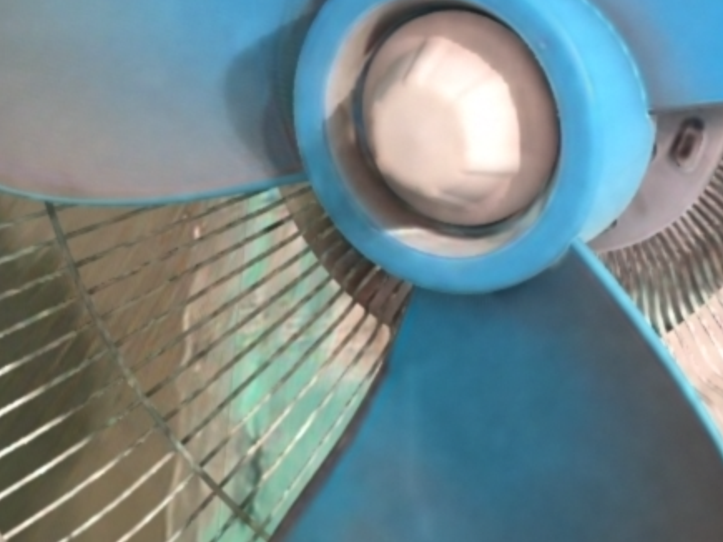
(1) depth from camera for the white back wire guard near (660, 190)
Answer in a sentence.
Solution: The white back wire guard near (660, 190) has a depth from the camera of 46 centimetres.
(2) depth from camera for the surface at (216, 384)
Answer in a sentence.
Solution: The surface at (216, 384) has a depth from the camera of 102 centimetres.
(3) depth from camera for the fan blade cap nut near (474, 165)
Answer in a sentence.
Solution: The fan blade cap nut near (474, 165) has a depth from the camera of 41 centimetres.
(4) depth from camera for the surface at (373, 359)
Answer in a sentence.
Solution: The surface at (373, 359) has a depth from the camera of 100 centimetres.
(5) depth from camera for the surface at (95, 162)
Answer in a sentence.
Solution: The surface at (95, 162) has a depth from the camera of 48 centimetres.
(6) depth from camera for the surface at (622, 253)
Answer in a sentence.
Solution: The surface at (622, 253) has a depth from the camera of 48 centimetres.
